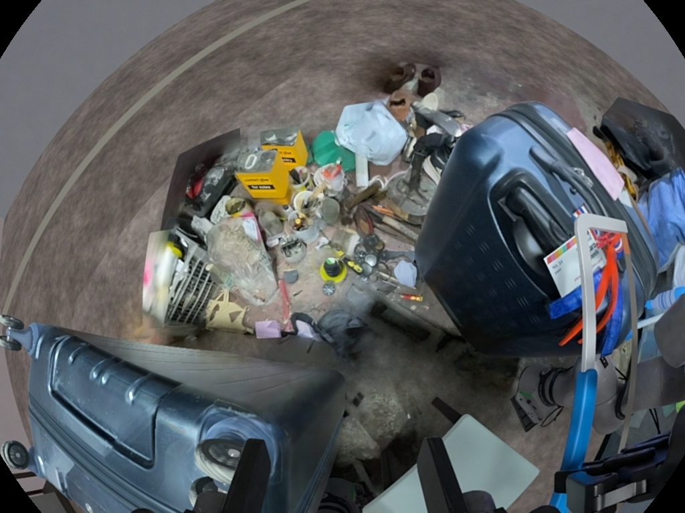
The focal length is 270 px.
**Question:** how far apart the blue hacksaw at <578, 454> and the surface at <420, 238>
**Answer:** About 619 millimetres

**Question:** The surface at <237, 130> or the blue hacksaw at <578, 454>, farther from camera?
**Answer:** The surface at <237, 130>

**Question:** Not the pixel distance, the real one: how far is the surface at <252, 165> from the surface at <224, 188>?
**Answer:** About 245 millimetres

**Question:** What's the camera's distance to the surface at <328, 168>?
**Answer:** About 991 millimetres

**Question:** Quick one: depth of the surface at <516, 399>?
**Answer:** About 694 millimetres

**Question:** How much is the distance from the surface at <587, 194> to the surface at <237, 130>?
**Answer:** About 1279 millimetres

**Question:** The surface at <252, 165> is it farther from camera than the surface at <224, 188>? Yes or no?
**Answer:** No

**Question:** Find the depth of the surface at <587, 194>.
**Answer:** About 248 millimetres

